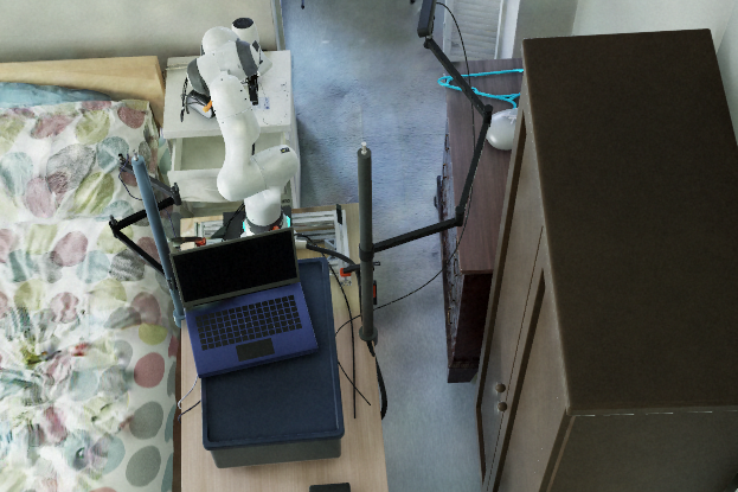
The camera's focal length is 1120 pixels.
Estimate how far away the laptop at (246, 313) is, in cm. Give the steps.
Real size ≈ 36.8 cm
Edges: (230, 239), (258, 365)
Apparent size = √((258 - 230)² + (365 - 239)²) = 129 px
Depth = focal length × real size / apparent size = 1120 × 36.8 / 129 = 319.5 cm
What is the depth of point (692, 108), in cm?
236.4
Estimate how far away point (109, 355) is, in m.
3.90
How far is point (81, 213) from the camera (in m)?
4.16
